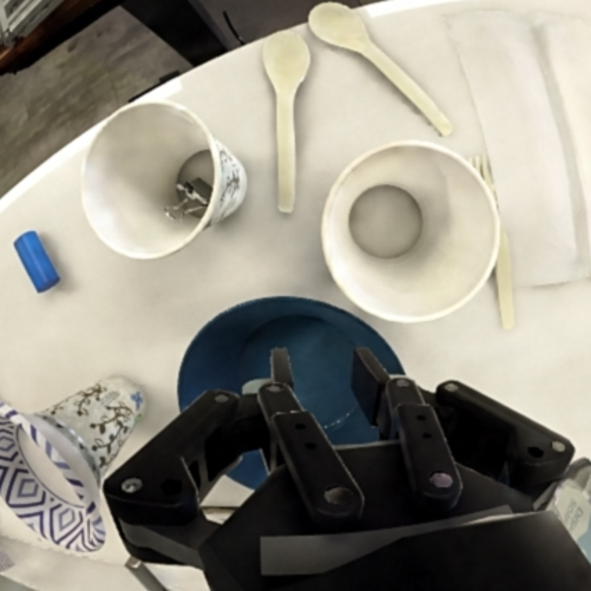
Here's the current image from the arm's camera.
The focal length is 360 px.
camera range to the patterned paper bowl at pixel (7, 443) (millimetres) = 225
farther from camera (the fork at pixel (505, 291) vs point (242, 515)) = fork at pixel (505, 291)
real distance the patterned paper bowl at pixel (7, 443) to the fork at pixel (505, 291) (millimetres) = 448
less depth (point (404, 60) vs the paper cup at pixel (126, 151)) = paper cup at pixel (126, 151)
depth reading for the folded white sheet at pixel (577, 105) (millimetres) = 217
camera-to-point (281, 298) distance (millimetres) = 229
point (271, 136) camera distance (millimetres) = 268
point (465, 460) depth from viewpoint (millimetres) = 114
